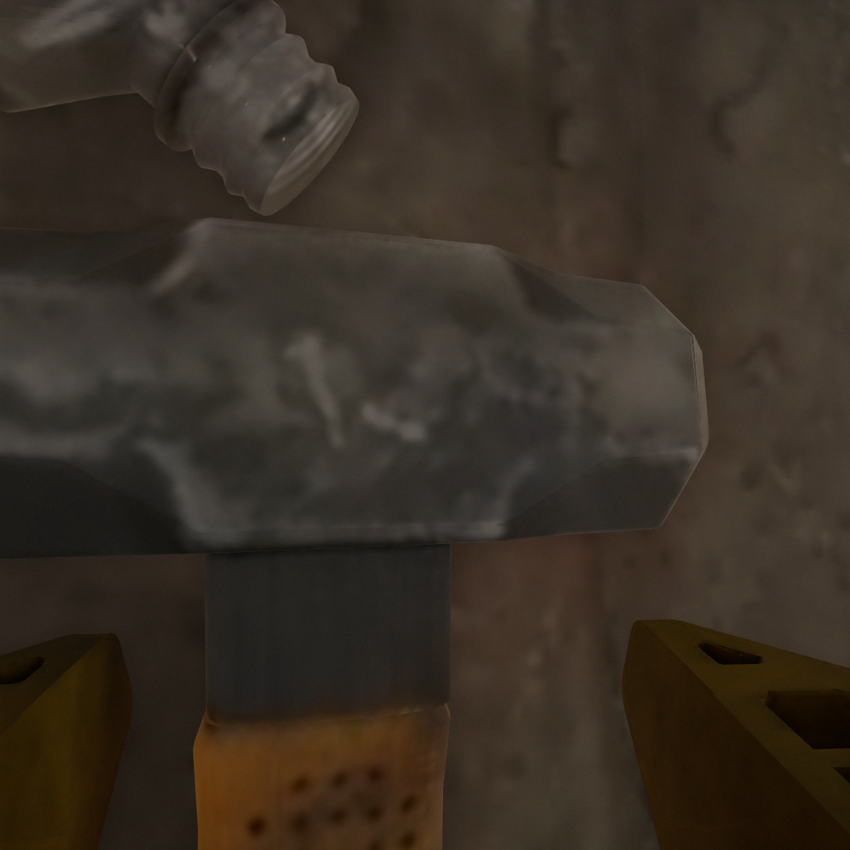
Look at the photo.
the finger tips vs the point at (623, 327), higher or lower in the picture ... Lower
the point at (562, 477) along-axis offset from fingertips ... 0.7 cm
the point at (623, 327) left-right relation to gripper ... Right
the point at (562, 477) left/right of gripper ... Right
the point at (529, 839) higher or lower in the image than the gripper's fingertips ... Lower
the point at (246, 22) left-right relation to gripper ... Left
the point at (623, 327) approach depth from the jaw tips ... 2.1 cm
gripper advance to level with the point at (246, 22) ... 4.9 cm
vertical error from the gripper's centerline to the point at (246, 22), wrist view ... Up: 7.2 cm
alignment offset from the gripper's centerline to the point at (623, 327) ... Right: 3.3 cm and up: 3.7 cm
